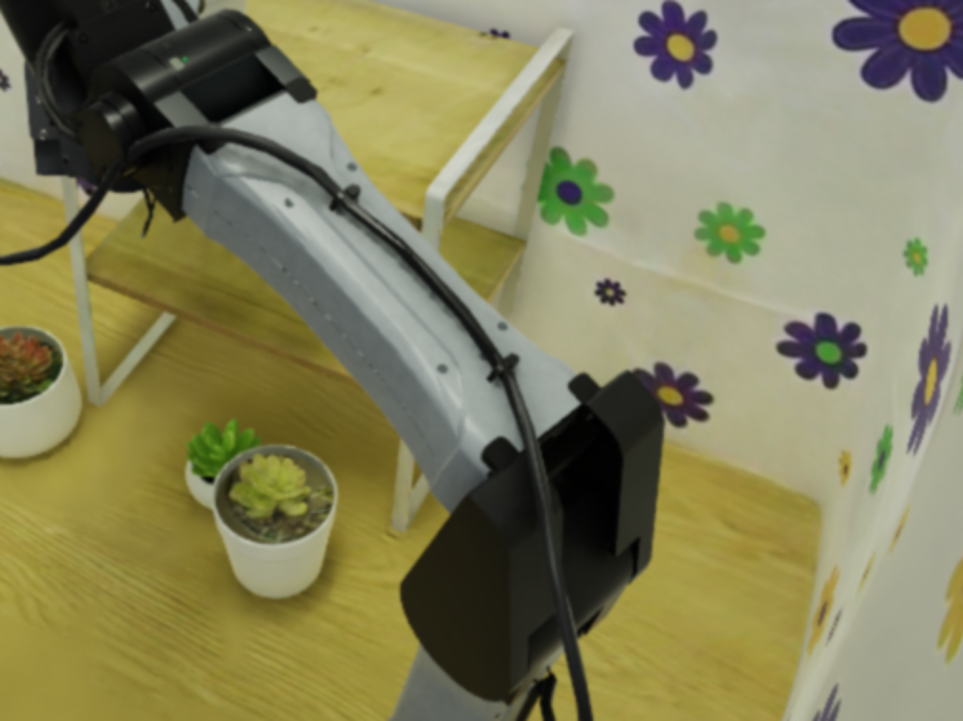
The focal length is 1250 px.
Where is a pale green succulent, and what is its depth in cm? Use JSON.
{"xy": [296, 515], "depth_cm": 89.8}
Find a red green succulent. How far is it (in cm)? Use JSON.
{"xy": [4, 386], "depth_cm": 101.4}
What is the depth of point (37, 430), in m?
1.015
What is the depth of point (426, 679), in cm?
60.8
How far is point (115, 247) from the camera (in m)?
0.990
